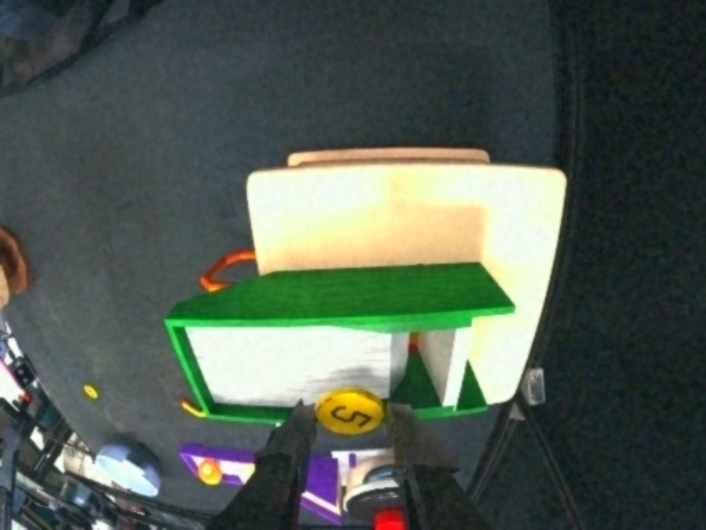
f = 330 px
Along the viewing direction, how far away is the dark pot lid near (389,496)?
31.2 cm

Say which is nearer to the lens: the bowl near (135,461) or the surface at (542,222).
The surface at (542,222)

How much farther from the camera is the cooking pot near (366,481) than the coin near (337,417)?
22.2 cm

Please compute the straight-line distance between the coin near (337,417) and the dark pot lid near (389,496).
29.8 cm

